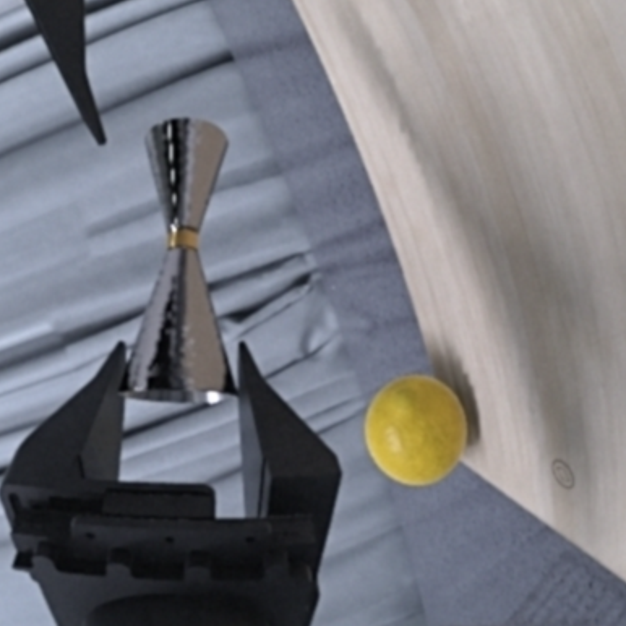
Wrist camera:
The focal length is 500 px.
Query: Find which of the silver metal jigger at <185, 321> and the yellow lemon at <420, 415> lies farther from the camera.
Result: The yellow lemon.
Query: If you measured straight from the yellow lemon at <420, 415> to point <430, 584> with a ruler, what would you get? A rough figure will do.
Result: About 19 inches.
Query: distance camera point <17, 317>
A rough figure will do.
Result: About 23 inches.
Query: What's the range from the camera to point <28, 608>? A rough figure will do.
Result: About 24 inches.
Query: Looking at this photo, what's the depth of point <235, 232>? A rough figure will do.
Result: About 26 inches.
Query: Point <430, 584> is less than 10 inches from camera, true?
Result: No.
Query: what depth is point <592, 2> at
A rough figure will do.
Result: About 4 inches.
